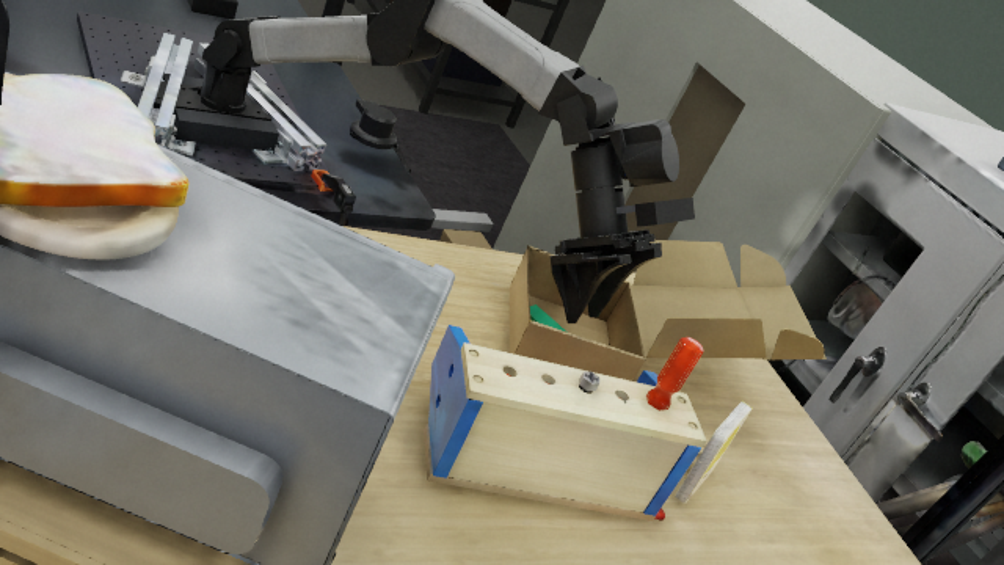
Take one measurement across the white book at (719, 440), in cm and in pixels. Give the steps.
Actual span ≈ 13.1 cm
Opposite edges: (680, 501), (744, 402)
Span in the image = √((744 - 680)² + (501 - 402)²) = 118 px
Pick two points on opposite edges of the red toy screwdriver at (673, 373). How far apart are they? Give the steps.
Actual span ≈ 8.2 cm
Opposite edges: (653, 408), (694, 340)
Span in the image = √((694 - 653)² + (408 - 340)²) = 79 px
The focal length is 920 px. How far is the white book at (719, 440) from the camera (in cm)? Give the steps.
Depth = focal length · actual span / span in the image = 920 · 13.1 / 118 = 102.1 cm
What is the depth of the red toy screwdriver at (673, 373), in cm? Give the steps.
Depth = focal length · actual span / span in the image = 920 · 8.2 / 79 = 95.5 cm
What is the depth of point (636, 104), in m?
2.253
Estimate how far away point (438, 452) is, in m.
0.874
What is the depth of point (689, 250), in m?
1.233
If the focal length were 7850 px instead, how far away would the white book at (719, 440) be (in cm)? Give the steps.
Depth = focal length · actual span / span in the image = 7850 · 13.1 / 118 = 871.5 cm
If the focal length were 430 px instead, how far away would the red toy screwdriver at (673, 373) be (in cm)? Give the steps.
Depth = focal length · actual span / span in the image = 430 · 8.2 / 79 = 44.6 cm
